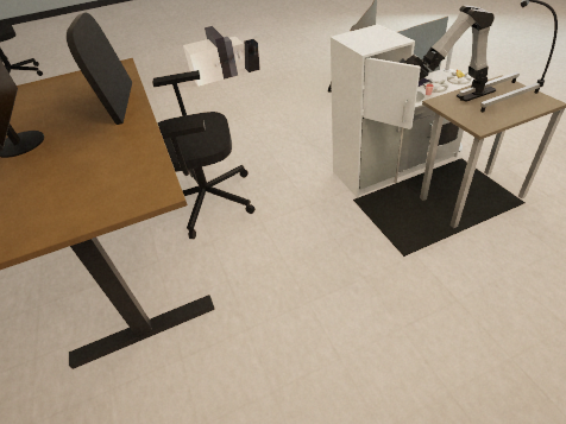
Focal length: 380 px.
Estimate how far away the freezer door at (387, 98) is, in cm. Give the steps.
Physical span ≈ 30.5 cm
Edge pixels: (384, 123), (393, 61)
Span in the image = √((393 - 384)² + (123 - 61)²) = 63 px
Depth = focal length × physical span / span in the image = 380 × 30.5 / 63 = 184.0 cm
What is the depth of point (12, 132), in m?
1.640
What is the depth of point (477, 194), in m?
2.256
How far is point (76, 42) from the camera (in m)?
1.542
